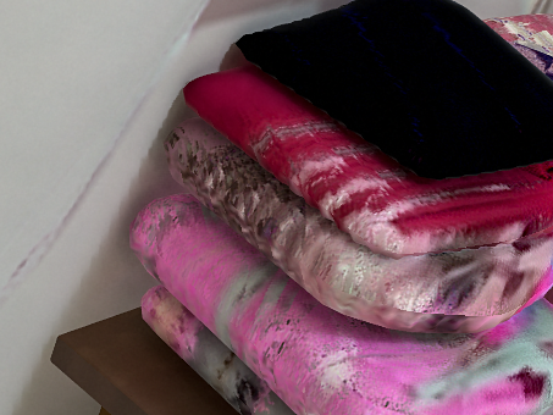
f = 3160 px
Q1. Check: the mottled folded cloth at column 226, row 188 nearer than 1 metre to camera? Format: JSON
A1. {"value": false}

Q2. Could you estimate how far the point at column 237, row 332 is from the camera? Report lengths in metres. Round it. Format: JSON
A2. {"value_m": 1.5}

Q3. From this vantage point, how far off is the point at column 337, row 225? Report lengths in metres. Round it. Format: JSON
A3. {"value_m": 1.5}

